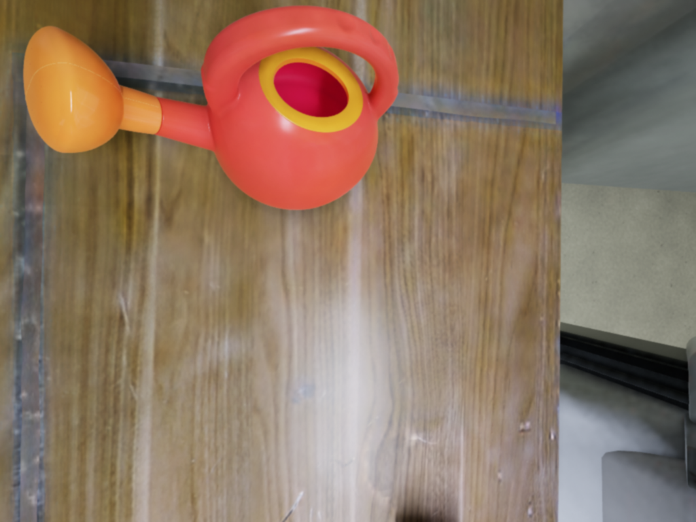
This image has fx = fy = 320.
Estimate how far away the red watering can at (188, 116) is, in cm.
17.9
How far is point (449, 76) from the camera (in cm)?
31.1
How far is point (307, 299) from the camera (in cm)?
28.5
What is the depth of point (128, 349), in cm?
26.0
